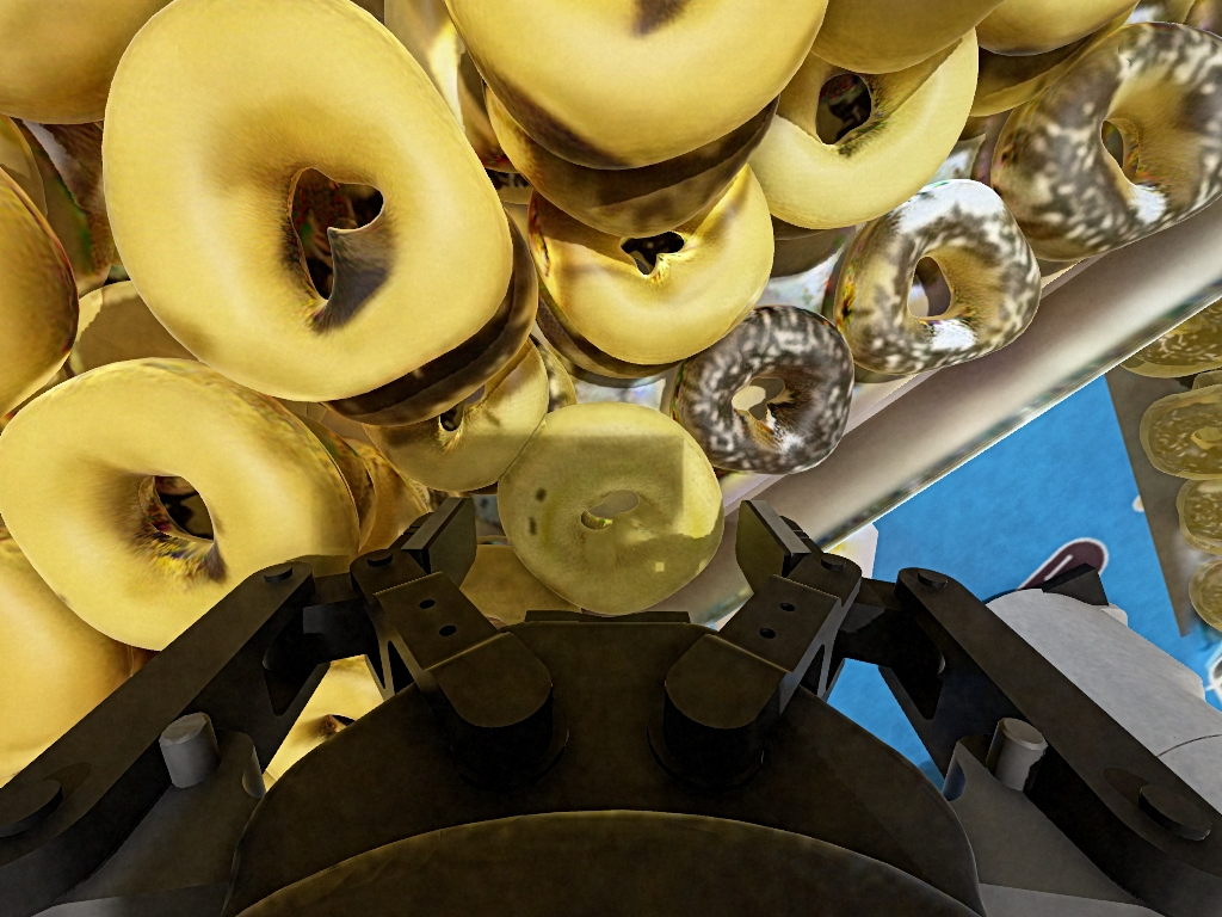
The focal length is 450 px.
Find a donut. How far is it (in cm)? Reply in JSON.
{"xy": [193, 91], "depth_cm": 7.8}
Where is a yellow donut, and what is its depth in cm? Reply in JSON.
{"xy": [668, 457], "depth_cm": 14.9}
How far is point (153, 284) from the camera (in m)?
0.09
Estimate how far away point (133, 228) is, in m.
0.08
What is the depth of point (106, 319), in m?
0.14
